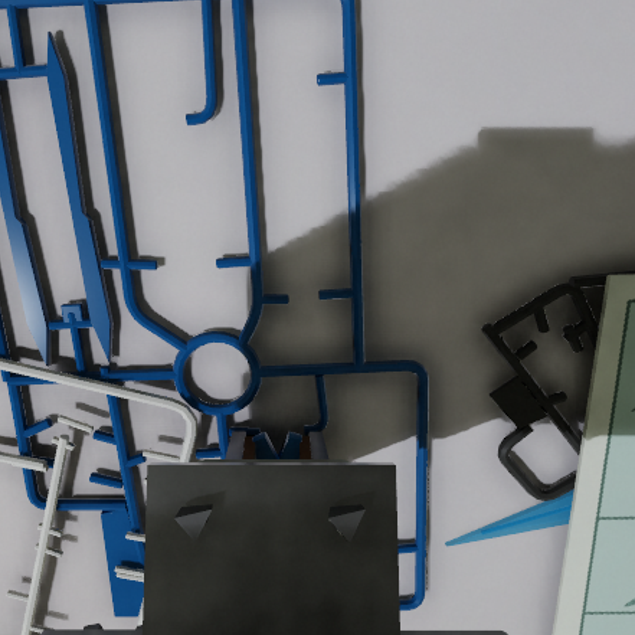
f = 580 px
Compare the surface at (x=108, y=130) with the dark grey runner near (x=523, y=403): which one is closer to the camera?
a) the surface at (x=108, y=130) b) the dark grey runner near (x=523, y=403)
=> a
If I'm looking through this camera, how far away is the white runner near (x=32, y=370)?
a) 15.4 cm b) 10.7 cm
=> a
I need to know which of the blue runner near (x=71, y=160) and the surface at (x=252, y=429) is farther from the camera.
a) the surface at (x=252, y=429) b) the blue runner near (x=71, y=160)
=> a
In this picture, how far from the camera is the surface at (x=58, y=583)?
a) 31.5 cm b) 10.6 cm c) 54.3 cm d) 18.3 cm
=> d
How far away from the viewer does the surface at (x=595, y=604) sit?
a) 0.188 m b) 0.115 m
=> a
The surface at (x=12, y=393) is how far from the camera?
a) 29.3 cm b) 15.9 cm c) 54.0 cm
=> b
